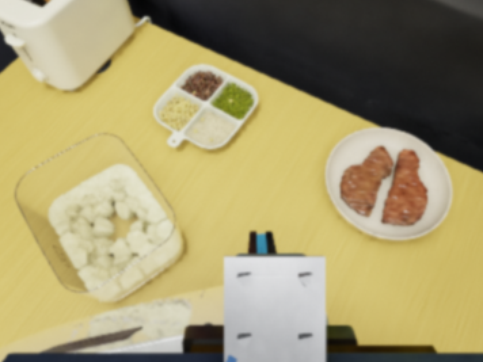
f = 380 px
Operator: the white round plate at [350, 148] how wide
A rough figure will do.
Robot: 21 centimeters
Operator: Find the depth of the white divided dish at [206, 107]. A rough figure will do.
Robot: 70 centimeters
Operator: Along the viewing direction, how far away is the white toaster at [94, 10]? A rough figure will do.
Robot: 67 centimeters
